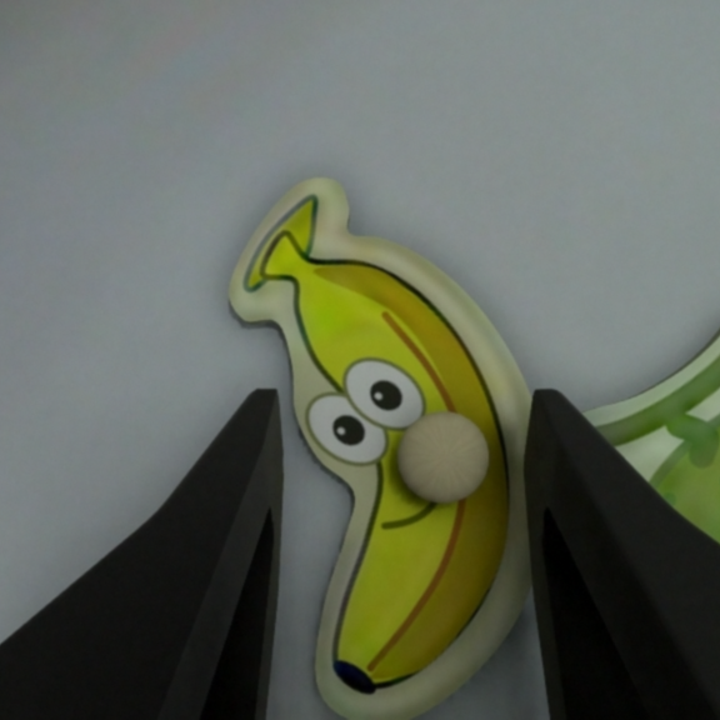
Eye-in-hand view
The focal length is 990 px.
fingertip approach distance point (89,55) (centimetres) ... 5.1
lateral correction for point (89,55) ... left
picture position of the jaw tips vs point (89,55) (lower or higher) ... lower
